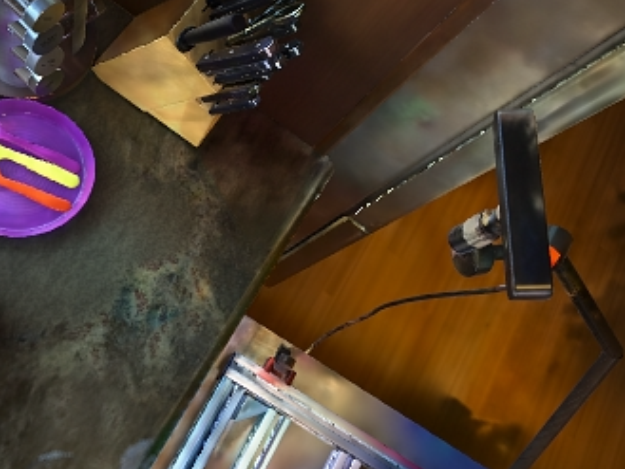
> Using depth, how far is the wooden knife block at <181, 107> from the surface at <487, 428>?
about 1577 millimetres
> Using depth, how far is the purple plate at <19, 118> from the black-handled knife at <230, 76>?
about 318 millimetres
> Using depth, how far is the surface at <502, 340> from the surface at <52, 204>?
about 1647 millimetres
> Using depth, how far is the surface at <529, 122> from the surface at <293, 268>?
about 1074 millimetres
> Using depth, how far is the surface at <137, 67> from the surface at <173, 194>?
about 185 millimetres
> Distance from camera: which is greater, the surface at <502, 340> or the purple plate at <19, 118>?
the surface at <502, 340>
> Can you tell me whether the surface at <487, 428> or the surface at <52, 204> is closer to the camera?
the surface at <52, 204>
